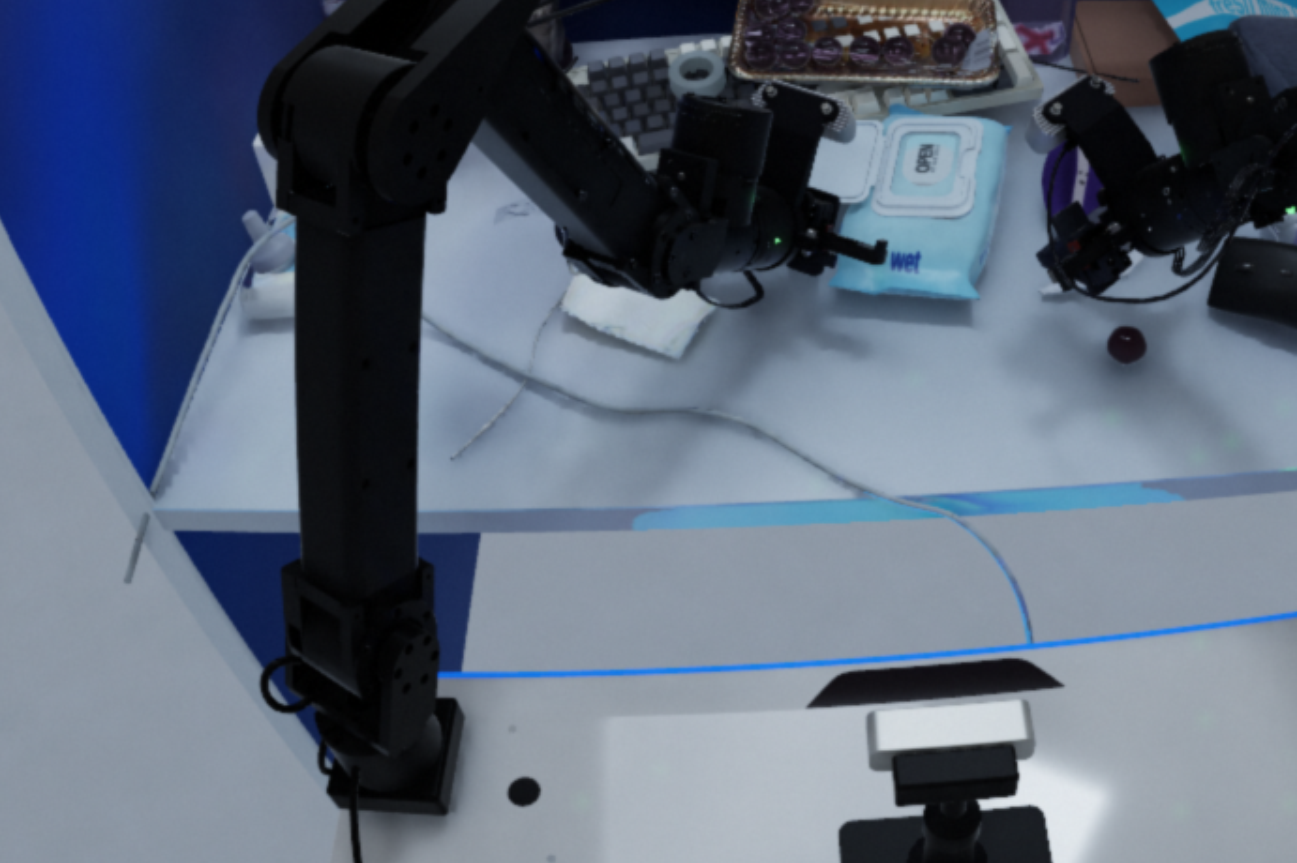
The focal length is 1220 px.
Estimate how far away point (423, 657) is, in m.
0.568
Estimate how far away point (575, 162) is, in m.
0.621
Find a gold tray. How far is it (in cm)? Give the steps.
Location: (779, 10)
Endpoints: (733, 30), (998, 39)
Size in the image = sqrt((998 - 733)^2 + (39 - 30)^2) = 265 px
Real size: about 23.6 cm
Distance = focal length * real size / size in the image = 1220 * 23.6 / 265 = 108.6 cm
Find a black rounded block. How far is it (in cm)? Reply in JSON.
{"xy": [1262, 271], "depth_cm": 86.5}
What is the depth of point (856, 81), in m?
1.045
